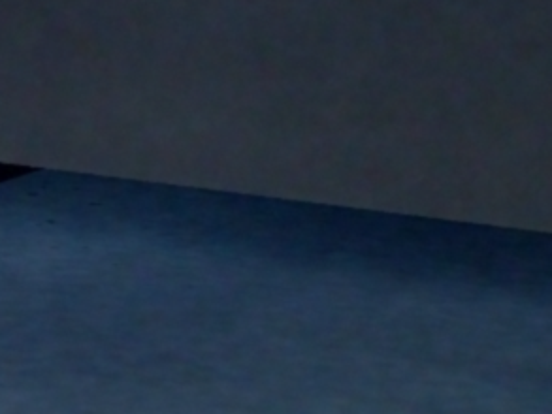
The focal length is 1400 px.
### Find the real distance, not the image one, between pixel (x=454, y=183) and pixel (x=400, y=191). Say it as you would aloud.
Three centimetres

### Find the real distance, not the image one, between pixel (x=475, y=98) and pixel (x=289, y=296). Say it as you would aloud.
Fifteen centimetres

### Find the real distance, not the image one, between pixel (x=93, y=347) and pixel (x=522, y=273). Say it as you would aloud.
Thirty-one centimetres

### i need the depth for pixel (x=93, y=347)
Say it as you would aloud.
Sixty-seven centimetres

